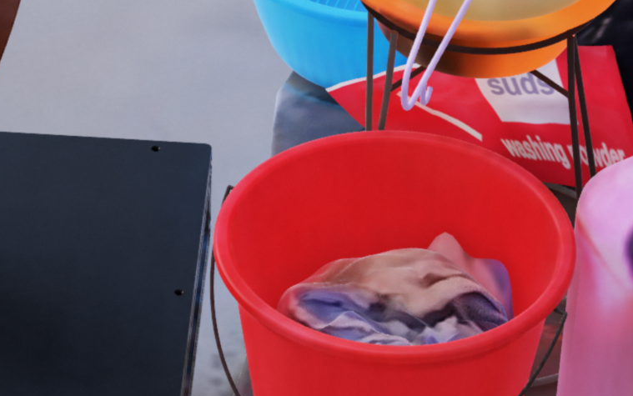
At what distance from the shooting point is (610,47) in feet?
15.086

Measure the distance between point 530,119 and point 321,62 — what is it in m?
0.247

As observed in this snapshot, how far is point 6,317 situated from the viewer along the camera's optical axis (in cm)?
441.5

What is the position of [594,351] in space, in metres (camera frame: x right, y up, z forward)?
(0.266, -0.147, 4.123)

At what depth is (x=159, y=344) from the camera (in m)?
4.388

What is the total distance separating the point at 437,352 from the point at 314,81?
822mm

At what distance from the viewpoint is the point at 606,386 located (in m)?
4.141

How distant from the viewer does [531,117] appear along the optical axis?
4522mm

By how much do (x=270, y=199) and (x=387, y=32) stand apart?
202 millimetres

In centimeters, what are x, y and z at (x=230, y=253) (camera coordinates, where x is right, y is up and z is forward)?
(-8.0, -5.2, 399.4)

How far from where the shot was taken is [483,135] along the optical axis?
4.525 m

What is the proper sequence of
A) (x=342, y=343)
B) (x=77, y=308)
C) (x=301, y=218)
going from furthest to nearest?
(x=77, y=308) → (x=301, y=218) → (x=342, y=343)

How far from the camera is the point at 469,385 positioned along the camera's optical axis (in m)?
3.960

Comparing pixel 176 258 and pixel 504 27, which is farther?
pixel 176 258

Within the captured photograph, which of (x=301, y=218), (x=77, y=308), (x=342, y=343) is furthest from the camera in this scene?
(x=77, y=308)

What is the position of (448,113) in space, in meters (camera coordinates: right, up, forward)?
(0.139, 0.089, 4.519)

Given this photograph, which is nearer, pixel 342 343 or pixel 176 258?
pixel 342 343

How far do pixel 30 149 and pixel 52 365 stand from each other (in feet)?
1.186

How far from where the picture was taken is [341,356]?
12.783 feet

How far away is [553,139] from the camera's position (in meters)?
4.522

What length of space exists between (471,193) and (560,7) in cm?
20.5

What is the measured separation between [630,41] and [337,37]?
317 millimetres

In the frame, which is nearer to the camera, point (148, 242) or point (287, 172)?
point (287, 172)
